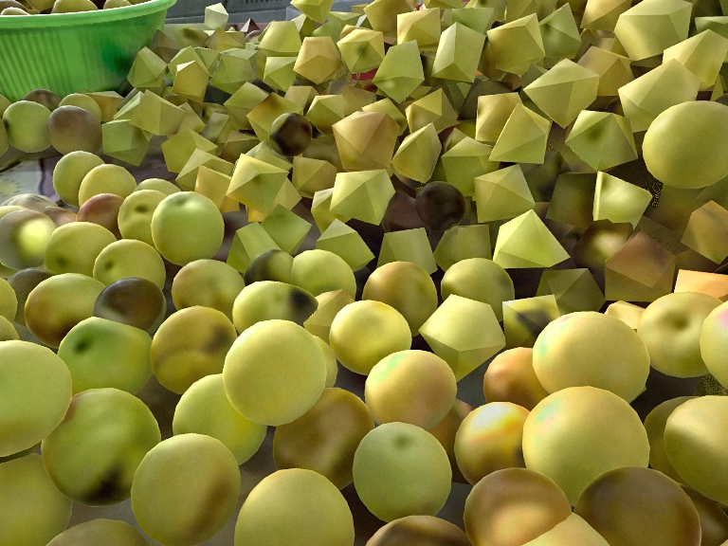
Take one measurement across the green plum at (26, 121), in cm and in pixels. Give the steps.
Real span ~ 4.1 cm
Opposite edges: (26, 100), (26, 152)
Span in the image = 152 - 100 = 52 px
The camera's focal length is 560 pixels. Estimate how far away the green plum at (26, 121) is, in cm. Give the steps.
Distance from the camera = focal length * real span / span in the image = 560 * 4.1 / 52 = 44.2 cm
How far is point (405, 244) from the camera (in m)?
0.313
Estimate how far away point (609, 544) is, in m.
0.143
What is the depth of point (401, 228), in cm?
32.7
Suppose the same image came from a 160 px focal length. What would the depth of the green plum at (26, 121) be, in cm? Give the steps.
Distance from the camera = focal length * real span / span in the image = 160 * 4.1 / 52 = 12.6 cm
